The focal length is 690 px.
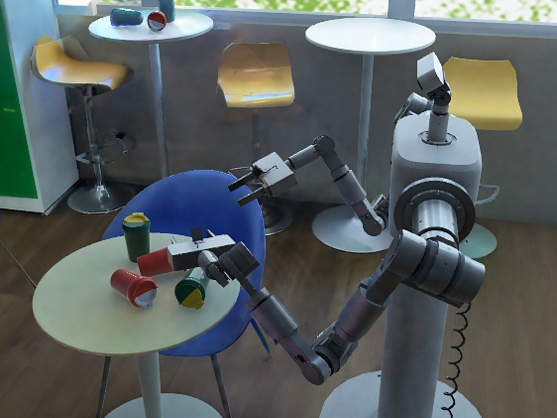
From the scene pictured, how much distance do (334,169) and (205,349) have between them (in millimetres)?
706

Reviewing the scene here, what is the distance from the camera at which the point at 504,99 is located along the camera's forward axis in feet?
10.576

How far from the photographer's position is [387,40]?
9.994 feet

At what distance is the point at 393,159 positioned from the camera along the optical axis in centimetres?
156.4

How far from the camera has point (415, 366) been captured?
1.869m

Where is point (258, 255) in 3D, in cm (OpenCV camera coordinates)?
(-6.8, 15.6, 229.3)

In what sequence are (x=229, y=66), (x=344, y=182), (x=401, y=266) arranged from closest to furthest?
(x=401, y=266)
(x=344, y=182)
(x=229, y=66)

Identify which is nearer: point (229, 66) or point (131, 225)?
point (131, 225)

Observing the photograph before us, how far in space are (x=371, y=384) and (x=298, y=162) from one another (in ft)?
2.524

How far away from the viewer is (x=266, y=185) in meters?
2.058

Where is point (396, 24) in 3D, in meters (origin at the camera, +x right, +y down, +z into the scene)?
(0.568, -0.884, 3.291)

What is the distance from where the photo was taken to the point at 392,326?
72.87 inches

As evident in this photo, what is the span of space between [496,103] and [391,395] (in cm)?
173.6

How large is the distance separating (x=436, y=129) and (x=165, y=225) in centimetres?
123.2

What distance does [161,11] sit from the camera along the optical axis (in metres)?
3.275

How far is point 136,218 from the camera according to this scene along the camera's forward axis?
2.121 meters

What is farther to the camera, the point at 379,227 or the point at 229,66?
the point at 229,66

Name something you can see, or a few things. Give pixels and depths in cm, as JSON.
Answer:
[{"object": "green tumbler", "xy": [134, 250], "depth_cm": 210.9}, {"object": "red tumbler", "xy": [124, 281], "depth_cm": 193.1}, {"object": "bar stool", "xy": [97, 83], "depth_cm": 345.3}, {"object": "teal rounded cylinder", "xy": [116, 19], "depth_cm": 322.1}, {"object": "teal cylindrical container", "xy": [166, 6], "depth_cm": 324.7}]
